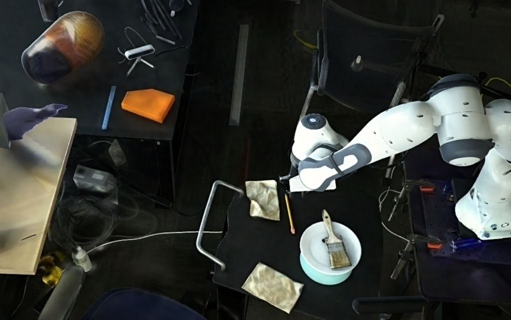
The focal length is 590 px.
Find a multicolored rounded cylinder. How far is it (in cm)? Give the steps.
Pixel: (69, 51)
Edges: (32, 79), (97, 19)
Size in pixels = sqrt((97 - 32)^2 + (79 - 19)^2) = 88 px
Actual size ≈ 38.1 cm
Depth = focal length * actual size / size in pixels = 590 * 38.1 / 88 = 255.4 cm
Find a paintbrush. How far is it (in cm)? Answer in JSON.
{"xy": [334, 247], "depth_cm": 184.0}
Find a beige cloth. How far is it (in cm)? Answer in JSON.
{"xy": [267, 202], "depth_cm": 203.4}
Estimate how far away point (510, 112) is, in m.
1.36
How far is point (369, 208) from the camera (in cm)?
205.4
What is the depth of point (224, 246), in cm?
192.2
